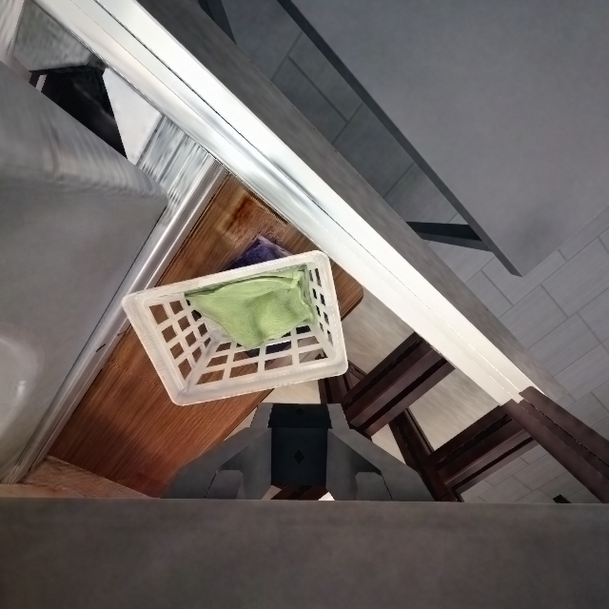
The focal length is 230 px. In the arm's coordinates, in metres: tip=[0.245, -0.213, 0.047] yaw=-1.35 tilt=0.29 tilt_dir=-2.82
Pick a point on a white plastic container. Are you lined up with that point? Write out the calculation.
White plastic container: pixel (134, 310)
Going straight down, the gripper lands at: (297, 298)
Gap right in the image ≈ -0.118 m
Gap up in the image ≈ 0.003 m
Image right, in the arm's axes = (cos(yaw), sin(yaw)) = (cos(-1.35), sin(-1.35)) = (0.219, -0.976)
Image up, in the arm's axes = (-sin(yaw), cos(yaw)) = (0.976, 0.219)
Move = gap right × image right + gap up × image up = -0.118 × (0.219, -0.976) + 0.003 × (0.976, 0.219) = (-0.023, 0.116) m
Target = tip + move = (0.245, -0.213) + (-0.023, 0.116) = (0.222, -0.097) m
Distance to move = √((-0.023)² + 0.116²) = 0.118 m
Lined up (within 0.02 m)? 0.118 ≥ 0.02, so no
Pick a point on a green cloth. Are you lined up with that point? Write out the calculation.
Green cloth: pixel (242, 318)
Going straight down, the gripper lands at: (297, 298)
Gap right in the image ≈ -0.052 m
Gap up in the image ≈ -0.022 m
Image right, in the arm's axes = (cos(yaw), sin(yaw)) = (cos(-1.35), sin(-1.35)) = (0.219, -0.976)
Image up, in the arm's axes = (-sin(yaw), cos(yaw)) = (0.976, 0.219)
Move = gap right × image right + gap up × image up = -0.052 × (0.219, -0.976) + (-0.022) × (0.976, 0.219) = (-0.033, 0.046) m
Target = tip + move = (0.245, -0.213) + (-0.033, 0.046) = (0.212, -0.167) m
Distance to move = √((-0.033)² + 0.046²) = 0.057 m
Lined up (within 0.02 m)? 0.057 ≥ 0.02, so no
